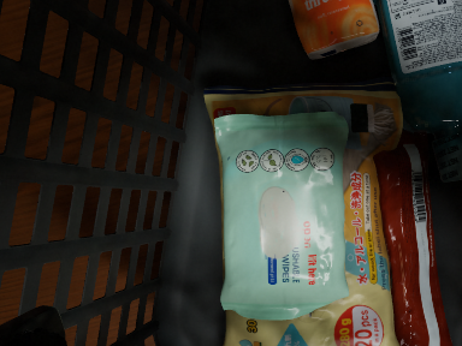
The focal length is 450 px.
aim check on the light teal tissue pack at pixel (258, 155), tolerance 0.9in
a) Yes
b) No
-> b
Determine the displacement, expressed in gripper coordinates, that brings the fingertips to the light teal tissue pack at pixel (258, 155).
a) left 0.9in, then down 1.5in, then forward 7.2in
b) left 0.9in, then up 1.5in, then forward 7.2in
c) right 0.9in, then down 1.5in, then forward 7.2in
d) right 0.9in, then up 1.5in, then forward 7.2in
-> a
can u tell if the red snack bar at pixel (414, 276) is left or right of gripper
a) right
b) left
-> a
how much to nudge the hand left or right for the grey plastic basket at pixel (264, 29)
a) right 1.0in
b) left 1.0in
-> b
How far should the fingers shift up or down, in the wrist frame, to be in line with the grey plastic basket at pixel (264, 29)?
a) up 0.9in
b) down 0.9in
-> a
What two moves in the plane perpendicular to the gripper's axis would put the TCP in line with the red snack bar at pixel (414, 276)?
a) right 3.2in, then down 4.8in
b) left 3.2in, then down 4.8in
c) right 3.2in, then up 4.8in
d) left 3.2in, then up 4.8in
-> a
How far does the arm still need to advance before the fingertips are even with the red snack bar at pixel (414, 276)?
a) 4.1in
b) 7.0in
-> b
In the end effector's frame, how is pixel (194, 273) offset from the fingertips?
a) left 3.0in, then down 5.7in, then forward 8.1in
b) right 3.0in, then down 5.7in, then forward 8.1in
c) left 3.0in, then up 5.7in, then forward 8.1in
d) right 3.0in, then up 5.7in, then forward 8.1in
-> a
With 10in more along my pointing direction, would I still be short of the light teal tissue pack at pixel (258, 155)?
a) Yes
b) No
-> b
